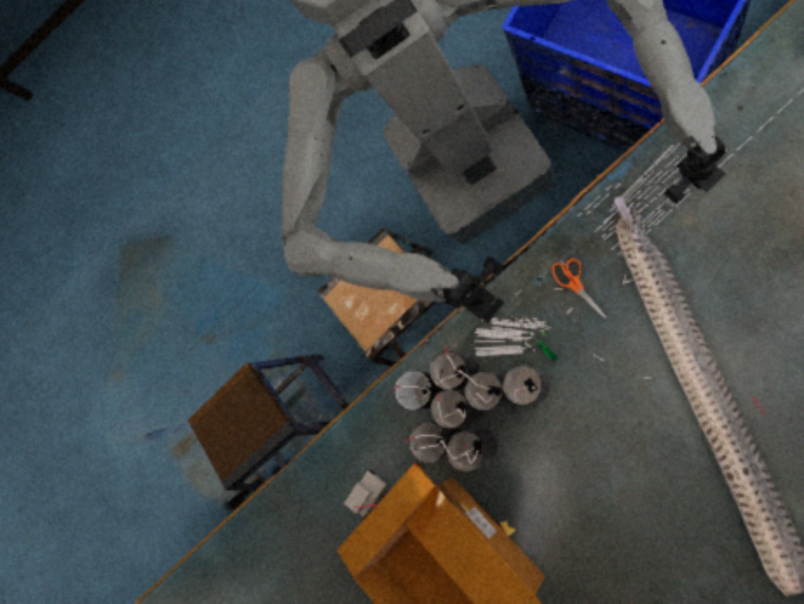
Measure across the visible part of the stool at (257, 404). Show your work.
Actual size: about 30.7 cm
Edges: (231, 377), (291, 440)
Size in the image = sqrt((291 - 231)^2 + (440 - 377)^2) = 87 px
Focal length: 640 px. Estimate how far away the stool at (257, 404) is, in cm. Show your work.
Distance = focal length * actual size / size in the image = 640 * 30.7 / 87 = 225.8 cm
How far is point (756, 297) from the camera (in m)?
1.605
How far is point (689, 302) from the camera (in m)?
1.642
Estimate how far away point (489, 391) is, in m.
1.695
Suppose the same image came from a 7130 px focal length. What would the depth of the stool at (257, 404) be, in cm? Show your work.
Distance = focal length * actual size / size in the image = 7130 * 30.7 / 87 = 2516.0 cm
